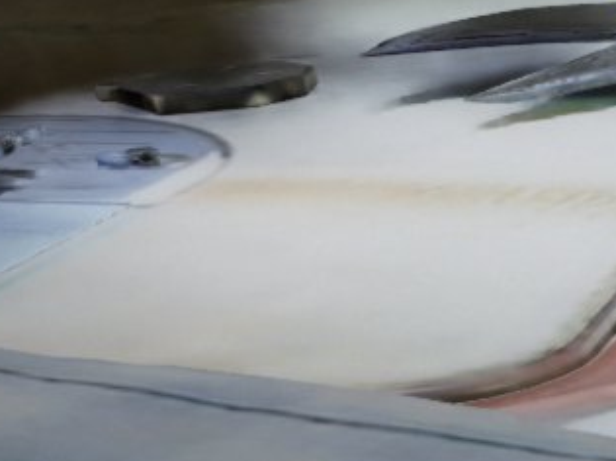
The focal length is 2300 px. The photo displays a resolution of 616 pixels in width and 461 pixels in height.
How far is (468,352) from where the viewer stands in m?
0.170

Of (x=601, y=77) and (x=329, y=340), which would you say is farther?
(x=601, y=77)

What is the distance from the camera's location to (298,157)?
24.5 cm

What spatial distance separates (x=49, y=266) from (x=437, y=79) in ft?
0.311

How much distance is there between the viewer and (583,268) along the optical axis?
0.191 meters

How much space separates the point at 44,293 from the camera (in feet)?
0.639

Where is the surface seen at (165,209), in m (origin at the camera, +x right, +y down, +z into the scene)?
(-0.014, -0.002, 0.224)

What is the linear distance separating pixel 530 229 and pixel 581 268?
15 millimetres

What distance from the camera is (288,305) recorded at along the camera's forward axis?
18.6 centimetres

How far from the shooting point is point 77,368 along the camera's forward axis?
0.163 metres

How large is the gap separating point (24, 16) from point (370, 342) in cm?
20.7

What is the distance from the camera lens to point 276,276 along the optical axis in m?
0.195

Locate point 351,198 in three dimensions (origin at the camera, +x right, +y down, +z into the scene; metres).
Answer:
(0.004, -0.003, 0.223)

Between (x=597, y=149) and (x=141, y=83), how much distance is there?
7.0 centimetres

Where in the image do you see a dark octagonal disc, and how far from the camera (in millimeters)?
(198, 83), 281 millimeters

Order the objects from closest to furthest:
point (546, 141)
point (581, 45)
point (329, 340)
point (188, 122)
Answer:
1. point (329, 340)
2. point (546, 141)
3. point (188, 122)
4. point (581, 45)

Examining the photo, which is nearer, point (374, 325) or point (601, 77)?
point (374, 325)

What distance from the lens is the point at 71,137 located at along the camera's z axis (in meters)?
0.264
